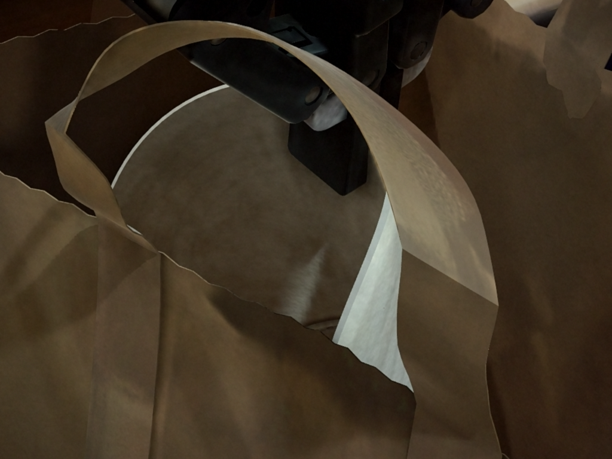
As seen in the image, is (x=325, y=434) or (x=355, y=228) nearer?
(x=325, y=434)

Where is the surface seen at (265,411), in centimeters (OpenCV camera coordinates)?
(-0.9, 3.9, 50.3)

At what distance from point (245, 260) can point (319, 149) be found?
0.06 m

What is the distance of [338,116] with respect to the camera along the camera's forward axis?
1.794ft

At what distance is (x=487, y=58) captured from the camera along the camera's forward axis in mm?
632

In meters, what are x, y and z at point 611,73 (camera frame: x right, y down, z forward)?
(0.076, -0.039, 0.584)

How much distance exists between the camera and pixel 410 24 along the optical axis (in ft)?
1.74

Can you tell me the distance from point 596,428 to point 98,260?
16.9cm

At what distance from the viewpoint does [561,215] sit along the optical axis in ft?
2.02

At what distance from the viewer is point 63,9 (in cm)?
242.8

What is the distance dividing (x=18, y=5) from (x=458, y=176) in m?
2.04

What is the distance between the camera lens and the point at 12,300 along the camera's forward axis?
1.798 ft

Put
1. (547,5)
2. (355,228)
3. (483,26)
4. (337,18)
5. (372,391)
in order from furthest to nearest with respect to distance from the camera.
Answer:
(547,5), (483,26), (355,228), (337,18), (372,391)

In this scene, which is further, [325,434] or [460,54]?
[460,54]

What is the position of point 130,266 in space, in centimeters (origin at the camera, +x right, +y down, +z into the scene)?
(-3.8, 0.8, 51.6)

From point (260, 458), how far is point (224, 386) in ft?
0.06

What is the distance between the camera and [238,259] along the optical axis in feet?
2.01

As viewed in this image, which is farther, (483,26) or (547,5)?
(547,5)

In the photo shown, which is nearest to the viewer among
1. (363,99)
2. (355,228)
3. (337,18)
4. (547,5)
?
(363,99)

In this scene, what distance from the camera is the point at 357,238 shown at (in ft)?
1.93

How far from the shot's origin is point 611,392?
0.62m

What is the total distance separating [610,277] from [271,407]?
13.5cm

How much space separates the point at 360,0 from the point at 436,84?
0.15 meters
